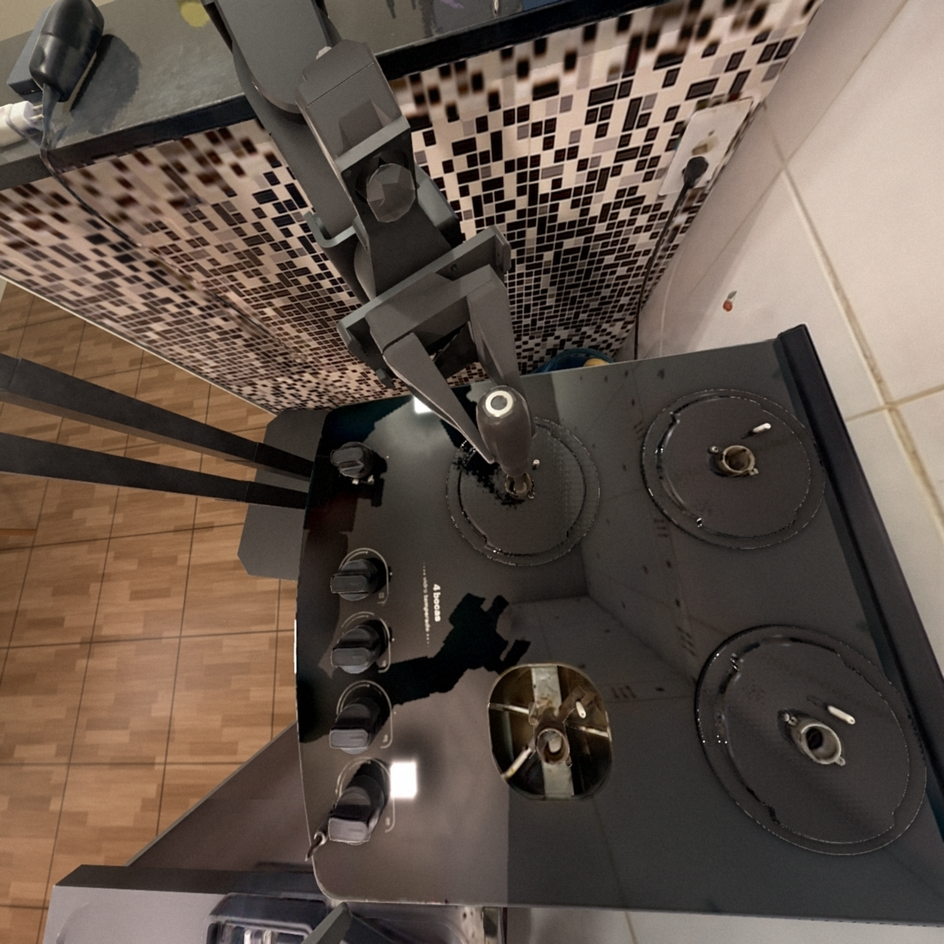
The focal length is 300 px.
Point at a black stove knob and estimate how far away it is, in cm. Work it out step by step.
Position in the image: (363, 804)
Endpoints: (336, 802), (378, 820)
Size in the image = sqrt((378 - 336)^2 + (820 - 802)^2) = 46 px
Actual size ≈ 4.2 cm
Depth = focal length * actual size / size in the image = 300 * 4.2 / 46 = 27.4 cm
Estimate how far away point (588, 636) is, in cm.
28.8
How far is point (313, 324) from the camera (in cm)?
72.3
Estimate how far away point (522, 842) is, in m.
0.262
